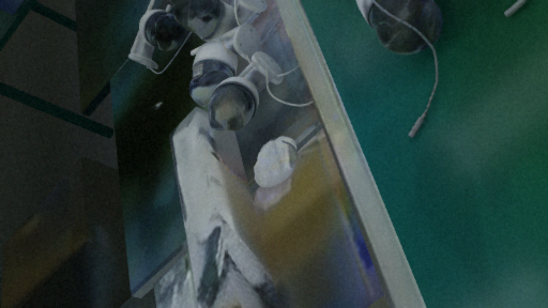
Q: Quick check: how far is the long box at (x=227, y=250) from the spot at (x=230, y=205)? In millimeters, please.
A: 107 mm
Q: What's the camera depth reading for the spot at (x=203, y=264)? In millimeters, please.
A: 1197 mm
Q: Find the distance between the long box at (x=227, y=250) and the camera. In millimeters, please.
A: 1166 mm
Q: Which is closest to the camera between the spot at (x=521, y=137) and the spot at (x=282, y=216)?
A: The spot at (x=521, y=137)
Q: Work out whether the spot at (x=202, y=304) or the spot at (x=440, y=227) is the more distant one.
A: The spot at (x=202, y=304)
